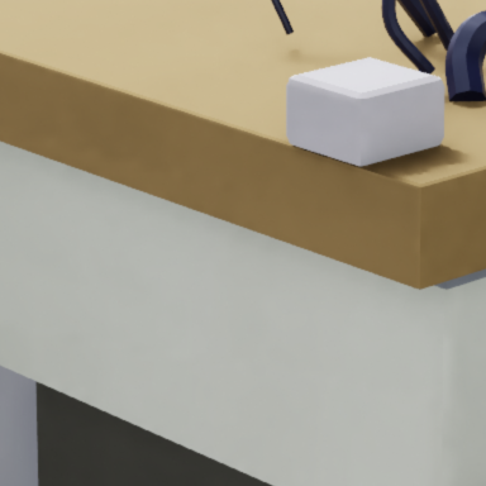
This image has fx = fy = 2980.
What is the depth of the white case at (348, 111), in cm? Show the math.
Actual size ≈ 5.5 cm
Edges: (286, 111), (444, 111)
Apparent size = 444 − 286 = 158 px
Depth = focal length × actual size / apparent size = 2980 × 5.5 / 158 = 103.7 cm
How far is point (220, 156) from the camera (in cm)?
106.4
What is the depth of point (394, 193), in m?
1.000
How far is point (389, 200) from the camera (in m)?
1.003
